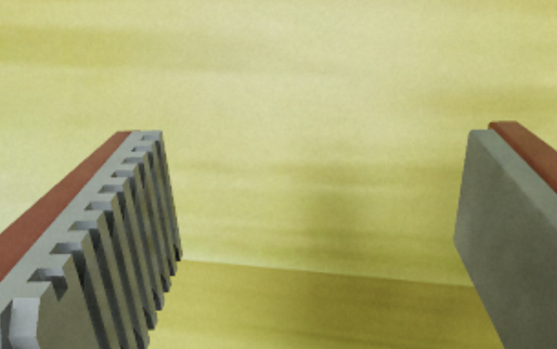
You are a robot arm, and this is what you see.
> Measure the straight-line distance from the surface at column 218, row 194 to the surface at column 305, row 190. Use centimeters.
3.1 cm
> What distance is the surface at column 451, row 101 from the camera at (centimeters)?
16.4 cm
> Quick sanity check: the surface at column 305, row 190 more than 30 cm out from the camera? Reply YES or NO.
NO
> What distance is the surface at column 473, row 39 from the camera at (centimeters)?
16.0 cm
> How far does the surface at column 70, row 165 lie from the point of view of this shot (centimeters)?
19.2 cm
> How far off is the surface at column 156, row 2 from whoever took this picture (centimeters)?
17.6 cm
